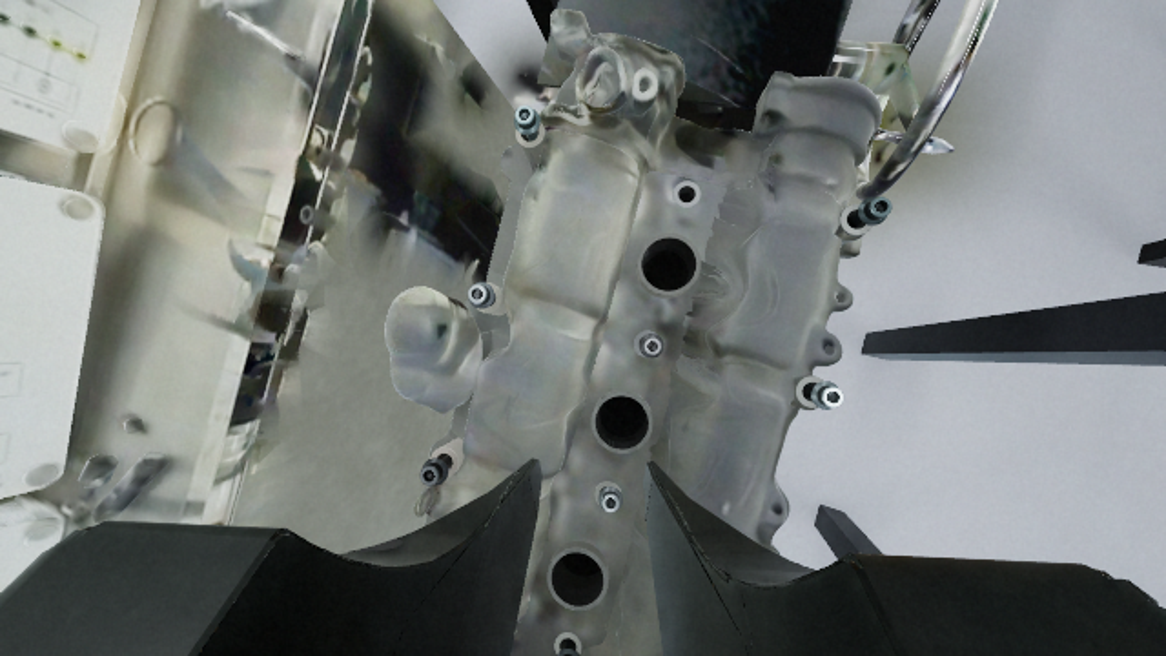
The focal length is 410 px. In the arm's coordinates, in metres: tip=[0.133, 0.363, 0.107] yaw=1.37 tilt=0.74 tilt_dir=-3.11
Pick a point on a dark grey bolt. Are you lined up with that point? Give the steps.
Dark grey bolt: pixel (871, 212)
Spot straight below the gripper: (642, 407)
Error right in the picture ≈ 0.105 m
Error up in the picture ≈ 0.095 m
Picture right, in the arm's axes = (cos(yaw), sin(yaw)) = (cos(1.37), sin(1.37)) = (0.199, 0.980)
Picture up, in the arm's axes = (-sin(yaw), cos(yaw)) = (-0.980, 0.199)
Move = error right * picture right + error up * picture up = 0.105 * (0.199, 0.980) + 0.095 * (-0.980, 0.199) = (-0.072, 0.122) m
Target = tip + move = (0.133, 0.363) + (-0.072, 0.122) = (0.061, 0.485) m
Distance to move = sqrt((-0.072)^2 + 0.122^2) = 0.142 m
Lined up (within 0.02 m)? 0.142 >= 0.02, so no
